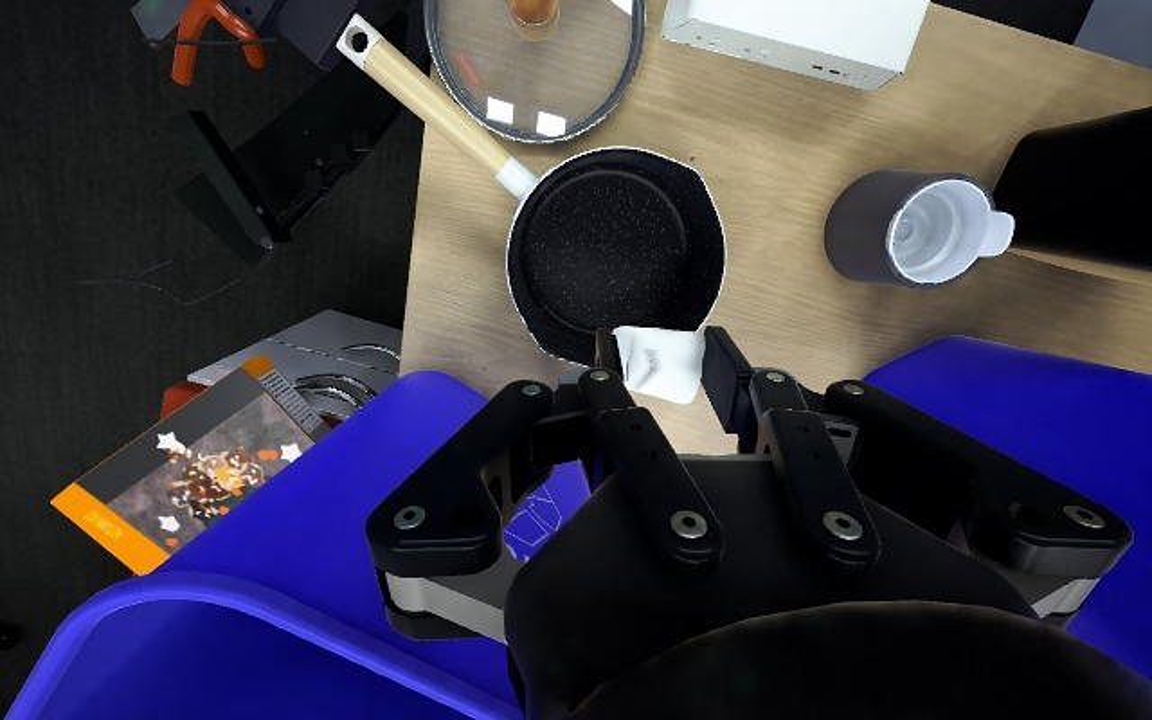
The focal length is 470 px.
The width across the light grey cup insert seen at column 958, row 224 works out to 8.4 centimetres.
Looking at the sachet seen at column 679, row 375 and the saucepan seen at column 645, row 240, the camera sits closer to the sachet.
